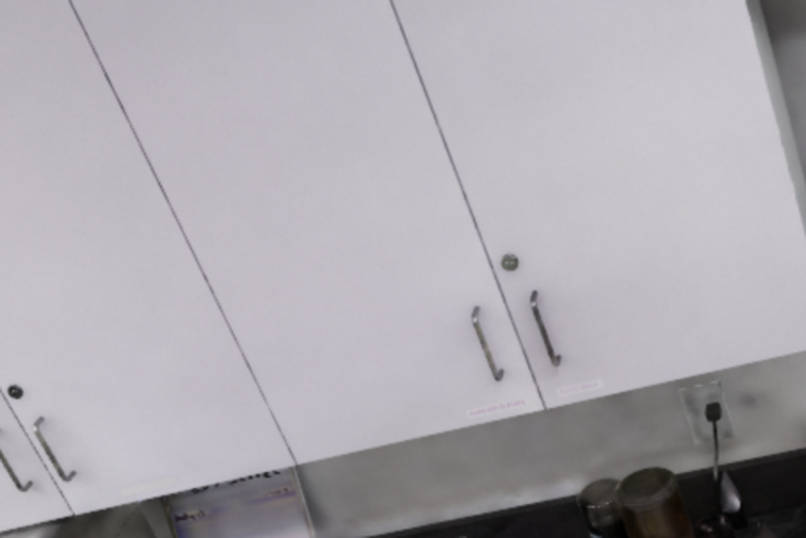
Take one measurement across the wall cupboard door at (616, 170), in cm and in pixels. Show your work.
Physical span ≈ 40.2 cm
Edges: (471, 208), (778, 129)
Span in pixels = √((778 − 471)² + (208 − 129)²) = 317 px
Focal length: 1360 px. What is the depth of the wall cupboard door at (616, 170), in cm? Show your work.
Depth = focal length × physical span / span in pixels = 1360 × 40.2 / 317 = 172.5 cm
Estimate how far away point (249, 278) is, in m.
1.881
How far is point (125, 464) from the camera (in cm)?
208.5
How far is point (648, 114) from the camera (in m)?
1.671
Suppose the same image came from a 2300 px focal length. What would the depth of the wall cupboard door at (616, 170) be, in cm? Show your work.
Depth = focal length × physical span / span in pixels = 2300 × 40.2 / 317 = 291.7 cm
